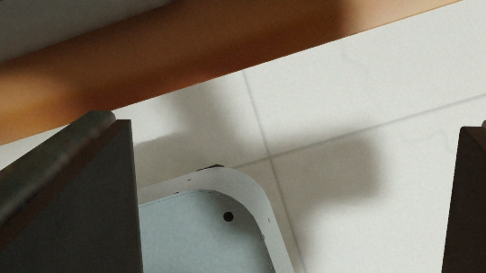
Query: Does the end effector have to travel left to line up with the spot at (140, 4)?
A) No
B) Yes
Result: B
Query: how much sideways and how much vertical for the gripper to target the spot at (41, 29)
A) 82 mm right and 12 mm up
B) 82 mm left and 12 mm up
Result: B
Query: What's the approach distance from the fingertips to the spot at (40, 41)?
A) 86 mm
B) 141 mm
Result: B
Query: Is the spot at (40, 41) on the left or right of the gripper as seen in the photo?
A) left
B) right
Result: A
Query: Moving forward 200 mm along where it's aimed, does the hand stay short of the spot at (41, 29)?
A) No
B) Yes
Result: A
